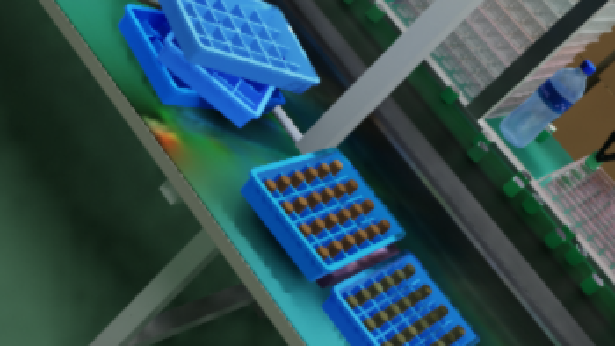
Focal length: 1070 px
When the blue water bottle at pixel (566,90) and the spot at (345,329) are compared by distance to the camera, the closer is the spot at (345,329).
The z-distance from the camera to the spot at (79,343) is 2.2 m.
Of the spot at (190,339) and the spot at (43,44), the lower depth value goes to the spot at (190,339).
Measured from the camera, the spot at (37,23) is 2.8 m away.
The distance between the lens and the spot at (413,208) is 1.8 m.
